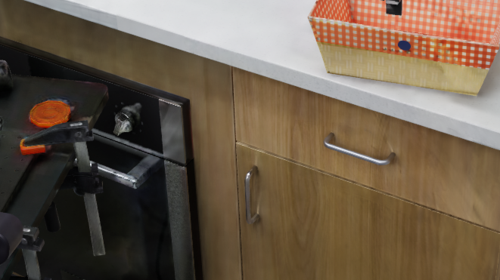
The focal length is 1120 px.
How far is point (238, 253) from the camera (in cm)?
196.0
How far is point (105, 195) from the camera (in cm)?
203.8
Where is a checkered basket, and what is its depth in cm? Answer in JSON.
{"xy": [436, 42], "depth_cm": 150.3}
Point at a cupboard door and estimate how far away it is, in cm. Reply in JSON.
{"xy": [392, 270], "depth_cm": 176.6}
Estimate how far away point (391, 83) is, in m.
1.588
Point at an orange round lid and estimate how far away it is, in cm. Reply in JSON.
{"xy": [41, 111], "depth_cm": 171.0}
